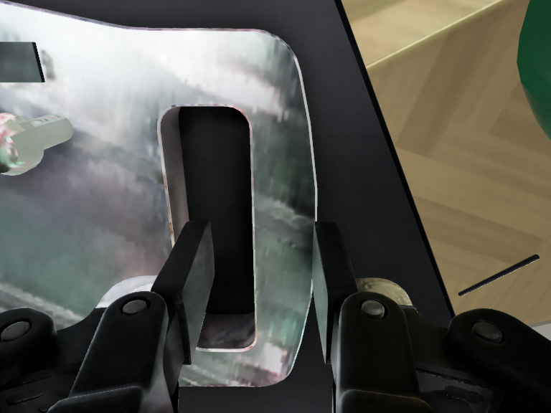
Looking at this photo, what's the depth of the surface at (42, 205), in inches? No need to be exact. 4 in.
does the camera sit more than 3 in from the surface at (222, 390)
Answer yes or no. Yes.
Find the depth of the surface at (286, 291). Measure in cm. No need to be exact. 12 cm.
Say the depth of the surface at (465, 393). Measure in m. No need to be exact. 0.06 m.
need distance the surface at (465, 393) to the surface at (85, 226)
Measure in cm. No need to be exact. 11 cm.
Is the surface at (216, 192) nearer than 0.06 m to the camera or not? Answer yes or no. No.
